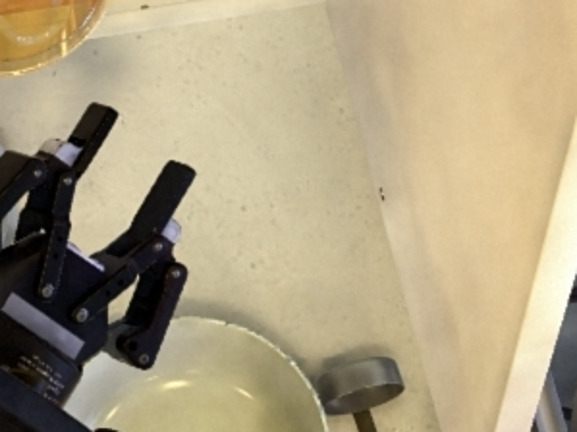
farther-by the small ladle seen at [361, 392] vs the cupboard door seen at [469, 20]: 0.91 metres
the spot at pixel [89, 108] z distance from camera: 2.09 metres
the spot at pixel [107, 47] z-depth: 2.71 metres
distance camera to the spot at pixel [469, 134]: 1.78 metres
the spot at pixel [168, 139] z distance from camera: 2.68 metres
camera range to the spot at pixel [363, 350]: 2.64 metres
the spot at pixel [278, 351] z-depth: 2.57 metres
